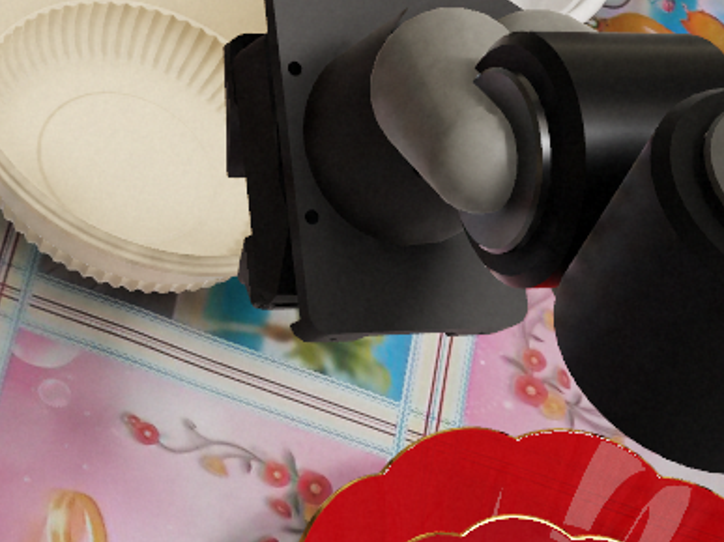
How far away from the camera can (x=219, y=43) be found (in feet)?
2.804

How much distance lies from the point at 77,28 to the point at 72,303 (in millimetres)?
110

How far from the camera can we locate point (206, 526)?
76.7cm

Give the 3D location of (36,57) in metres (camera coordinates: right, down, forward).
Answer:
(-0.112, -0.074, 0.839)

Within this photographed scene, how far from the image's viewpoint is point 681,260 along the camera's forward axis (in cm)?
47.5

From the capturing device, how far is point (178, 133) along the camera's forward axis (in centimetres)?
84.6

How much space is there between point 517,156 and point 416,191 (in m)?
0.073

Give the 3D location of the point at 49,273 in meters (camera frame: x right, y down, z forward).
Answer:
(-0.102, 0.001, 0.796)

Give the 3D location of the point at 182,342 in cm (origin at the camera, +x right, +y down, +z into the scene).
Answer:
(-5.9, 2.4, 80.1)

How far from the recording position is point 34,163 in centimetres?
81.7

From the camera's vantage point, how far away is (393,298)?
63.8cm

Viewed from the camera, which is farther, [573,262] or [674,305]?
[573,262]

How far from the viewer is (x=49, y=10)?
0.833 m

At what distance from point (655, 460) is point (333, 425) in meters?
0.120

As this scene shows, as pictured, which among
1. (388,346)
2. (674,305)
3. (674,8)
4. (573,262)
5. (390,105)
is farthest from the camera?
(674,8)

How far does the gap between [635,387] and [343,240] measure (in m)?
0.154

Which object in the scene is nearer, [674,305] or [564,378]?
[674,305]

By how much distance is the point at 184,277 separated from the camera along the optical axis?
0.782 metres

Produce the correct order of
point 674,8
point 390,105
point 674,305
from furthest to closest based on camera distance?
point 674,8
point 390,105
point 674,305

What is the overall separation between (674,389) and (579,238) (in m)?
0.051

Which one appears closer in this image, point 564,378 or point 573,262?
point 573,262

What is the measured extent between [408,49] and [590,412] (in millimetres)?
296

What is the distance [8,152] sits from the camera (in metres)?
0.816
